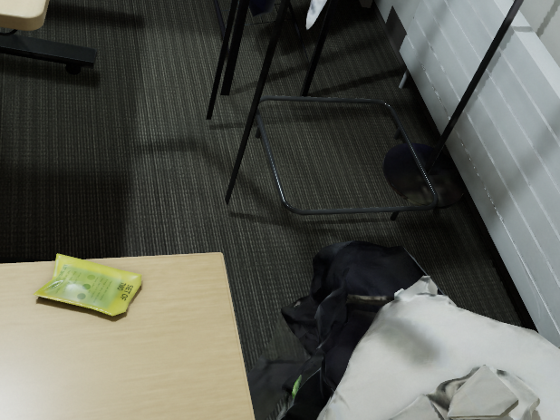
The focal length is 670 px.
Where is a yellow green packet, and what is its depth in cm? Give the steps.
Position in the image: (116, 296)
Opposite edges: (52, 276), (133, 296)
Apparent size = √((133 - 52)² + (296 - 276)²) = 83 px
Actual size ≈ 8.9 cm
Depth = focal length × actual size / apparent size = 670 × 8.9 / 83 = 71.8 cm
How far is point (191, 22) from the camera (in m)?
2.37
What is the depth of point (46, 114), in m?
1.90
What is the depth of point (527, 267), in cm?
175.1
